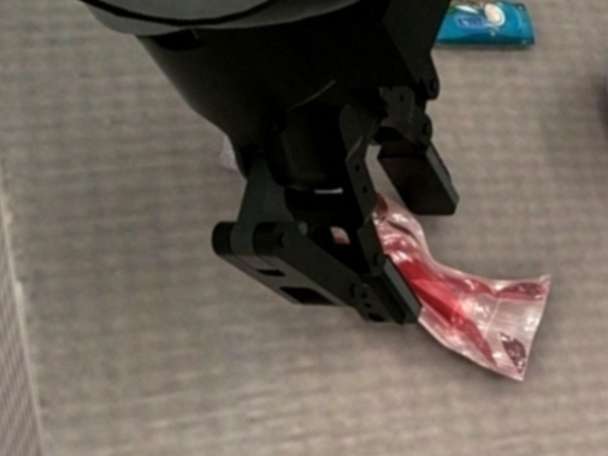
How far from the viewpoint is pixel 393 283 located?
45.6cm

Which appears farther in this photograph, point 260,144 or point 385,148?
point 385,148

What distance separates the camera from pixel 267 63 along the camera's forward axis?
0.370 meters

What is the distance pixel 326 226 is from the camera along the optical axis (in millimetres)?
437

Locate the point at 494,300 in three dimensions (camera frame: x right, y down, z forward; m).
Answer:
(0.078, 0.030, 0.501)

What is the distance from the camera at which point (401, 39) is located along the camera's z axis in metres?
0.323

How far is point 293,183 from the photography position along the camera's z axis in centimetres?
40.4

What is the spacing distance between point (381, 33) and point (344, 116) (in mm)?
92

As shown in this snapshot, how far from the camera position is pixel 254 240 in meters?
0.392

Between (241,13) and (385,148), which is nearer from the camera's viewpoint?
(241,13)

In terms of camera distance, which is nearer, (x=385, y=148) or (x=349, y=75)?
(x=349, y=75)

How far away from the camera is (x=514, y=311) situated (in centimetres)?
50.2

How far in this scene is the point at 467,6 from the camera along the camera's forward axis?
56.9 cm

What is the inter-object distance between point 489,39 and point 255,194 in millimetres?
210

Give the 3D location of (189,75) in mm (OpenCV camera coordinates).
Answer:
(-35, -47, 379)

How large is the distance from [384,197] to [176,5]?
11.74 inches

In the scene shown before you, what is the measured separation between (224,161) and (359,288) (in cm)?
10.1

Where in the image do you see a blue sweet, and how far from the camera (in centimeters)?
(483,25), 56.7 centimeters
